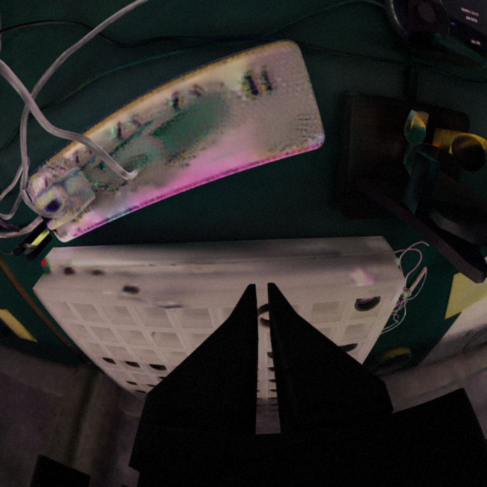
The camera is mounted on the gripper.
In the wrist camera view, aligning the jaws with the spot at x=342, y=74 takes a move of 2.3 inches right and 4.3 inches up.
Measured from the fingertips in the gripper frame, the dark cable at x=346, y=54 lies 2.3 inches right, 4.9 inches up and 3.3 inches forward.
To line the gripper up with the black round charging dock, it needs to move 3.9 inches right.
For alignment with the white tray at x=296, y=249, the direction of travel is right.
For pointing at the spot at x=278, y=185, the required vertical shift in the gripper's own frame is up.
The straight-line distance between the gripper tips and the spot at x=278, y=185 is 4.1 inches.
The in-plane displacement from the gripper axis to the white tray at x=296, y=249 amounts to 1.3 inches right and 1.2 inches down.
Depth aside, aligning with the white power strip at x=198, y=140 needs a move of 1.5 inches left and 2.4 inches up.
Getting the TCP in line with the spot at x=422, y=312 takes 9.9 inches right and 6.2 inches down.
